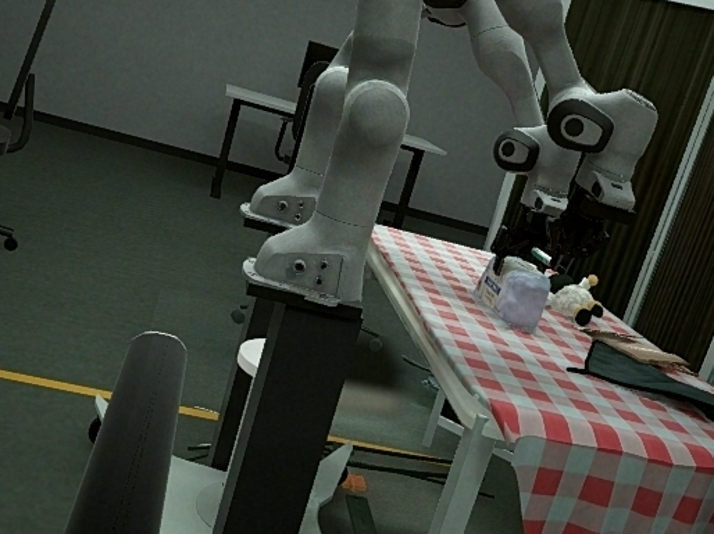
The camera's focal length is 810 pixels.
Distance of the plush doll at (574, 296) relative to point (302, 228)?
Looks like 0.77 meters.
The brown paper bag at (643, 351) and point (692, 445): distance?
It's about 0.44 meters.
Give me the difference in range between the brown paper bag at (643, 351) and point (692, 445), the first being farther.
The gap is 0.42 meters.
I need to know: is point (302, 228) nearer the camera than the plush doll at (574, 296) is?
yes
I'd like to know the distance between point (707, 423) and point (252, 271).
Estimated: 0.84 meters.
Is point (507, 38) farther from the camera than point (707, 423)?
yes
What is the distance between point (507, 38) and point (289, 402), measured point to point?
0.88 meters or so.
